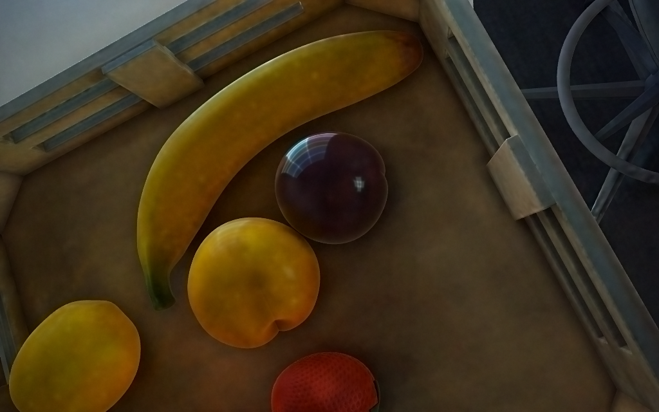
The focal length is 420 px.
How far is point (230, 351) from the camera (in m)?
0.228
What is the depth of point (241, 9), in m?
0.218
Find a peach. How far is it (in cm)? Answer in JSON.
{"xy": [259, 288], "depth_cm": 17.5}
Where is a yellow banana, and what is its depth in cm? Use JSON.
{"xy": [363, 55], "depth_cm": 20.0}
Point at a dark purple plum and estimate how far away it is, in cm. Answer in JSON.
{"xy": [338, 171], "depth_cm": 17.9}
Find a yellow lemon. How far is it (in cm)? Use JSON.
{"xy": [93, 342], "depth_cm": 20.0}
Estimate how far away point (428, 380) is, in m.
0.207
